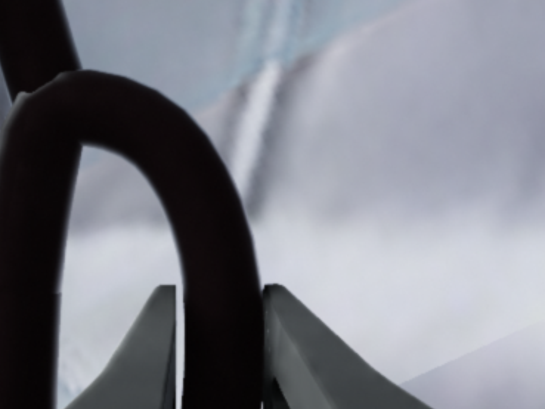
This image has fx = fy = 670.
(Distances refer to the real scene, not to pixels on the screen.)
The direct distance between the spot at (21, 186) and the spot at (101, 111) works out to 1.6 centimetres.
Of the spot at (185, 279) and the spot at (93, 400), the one in front from the camera's view is the spot at (93, 400).
The camera depth at the spot at (132, 158) is 10.0 centimetres.
The spot at (21, 186) lies at roughly 9.4 centimetres from the camera.
The range from the camera to the spot at (101, 111) is 9.6 centimetres.
The camera's distance to the spot at (39, 361) comes out to 9.5 centimetres.
The spot at (302, 318) appears at a camera distance of 8.9 centimetres.
